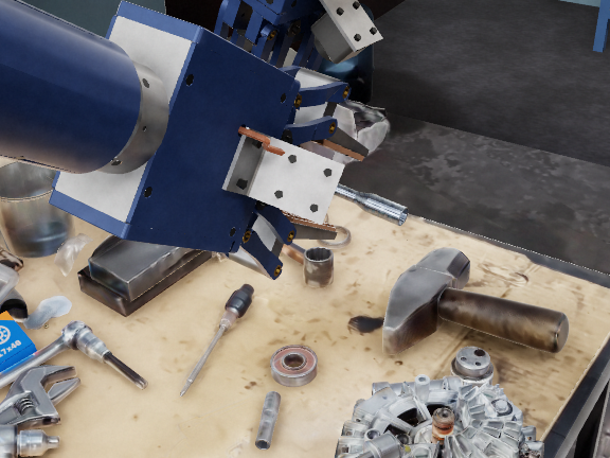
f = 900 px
Question: How far from the camera would you say the silver adjustable wrench at (36, 405) is? Roughly is fine. Tell me briefly.
Answer: 72 cm, roughly.

Question: the small metal cylinder at (267, 414) further from lens than point (589, 234)
Answer: No

Question: What's the depth of point (86, 33) in this frame? Roughly is fine. Tell me briefly.
Answer: Depth: 29 cm.

Question: From the camera's point of view, is point (218, 122) or the long handled ratchet at (78, 335) farther away? Tell me briefly.
Answer: The long handled ratchet at (78, 335) is the farther one.

Question: How far from the camera would you say point (413, 347) is? Roughly is fine. Tell me briefly.
Answer: 78 cm or so.

Question: Measure the straight-line distance from the hammer at (431, 303) to the long handled ratchet at (78, 335). Roughly is fine. Tell me briefly.
Answer: The distance is about 31 cm.

Question: What distance separates the hammer at (431, 303) from the camera? Roughly is fine. Tell me briefly.
Answer: Estimated at 78 cm.

